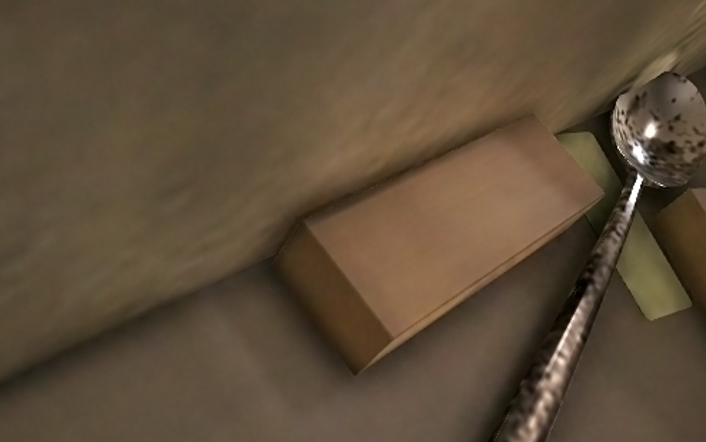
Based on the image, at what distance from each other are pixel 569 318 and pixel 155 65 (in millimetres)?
106

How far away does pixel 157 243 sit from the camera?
107 millimetres

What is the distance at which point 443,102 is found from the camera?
0.460 ft

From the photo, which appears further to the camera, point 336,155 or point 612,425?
point 612,425

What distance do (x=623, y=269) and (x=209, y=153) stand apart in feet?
0.390

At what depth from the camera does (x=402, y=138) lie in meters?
0.140

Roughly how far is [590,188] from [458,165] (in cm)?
3.6

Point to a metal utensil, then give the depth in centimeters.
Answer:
[673,149], 22.0 centimeters

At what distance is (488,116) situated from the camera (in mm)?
161

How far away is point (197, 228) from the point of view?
0.367 ft

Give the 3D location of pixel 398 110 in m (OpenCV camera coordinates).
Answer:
(0.008, -0.019, 0.130)

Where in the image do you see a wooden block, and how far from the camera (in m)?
(373, 288), 0.127 m

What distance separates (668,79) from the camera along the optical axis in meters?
0.230

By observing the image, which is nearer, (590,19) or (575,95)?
(590,19)

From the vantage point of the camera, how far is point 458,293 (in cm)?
13.5

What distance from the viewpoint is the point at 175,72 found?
3.17 inches

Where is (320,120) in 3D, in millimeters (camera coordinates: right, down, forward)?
(-5, -15, 114)

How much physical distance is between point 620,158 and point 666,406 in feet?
0.224
